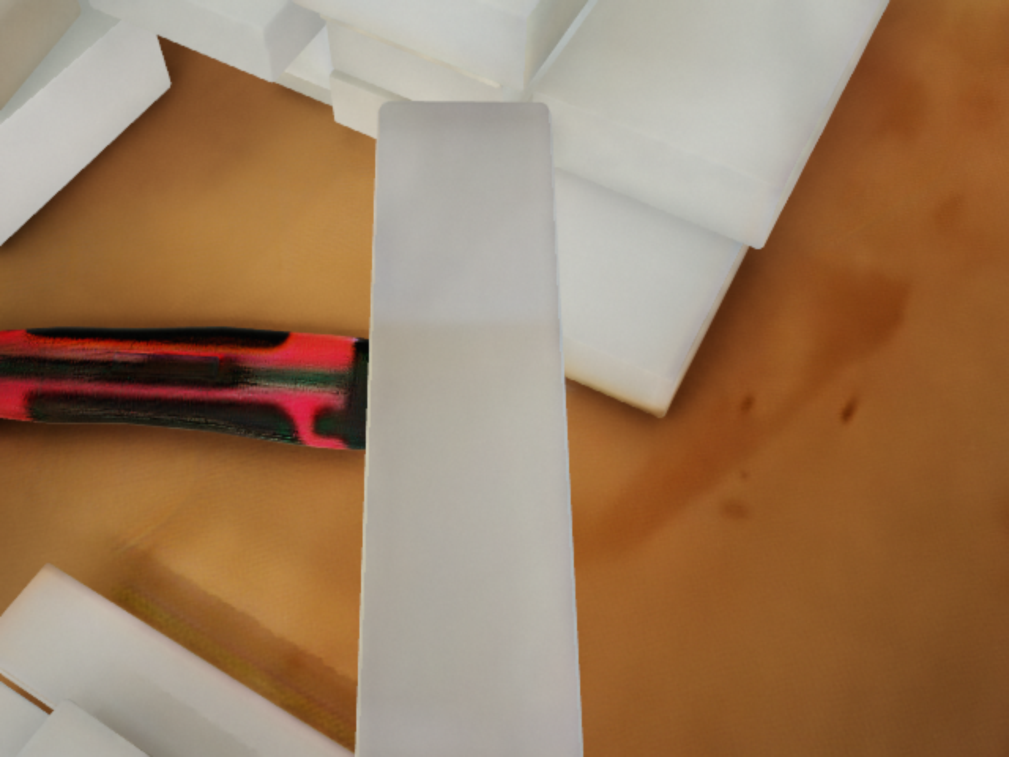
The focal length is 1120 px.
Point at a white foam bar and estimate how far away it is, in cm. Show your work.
Location: (465, 218)
Edge pixels: (365, 428), (567, 428)
Size in pixels = 567 - 365 = 202 px
True size ≈ 2.9 cm
Depth = focal length × true size / size in pixels = 1120 × 2.9 / 202 = 16.1 cm
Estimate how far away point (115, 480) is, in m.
0.37
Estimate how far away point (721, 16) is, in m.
0.41
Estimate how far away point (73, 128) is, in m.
0.42
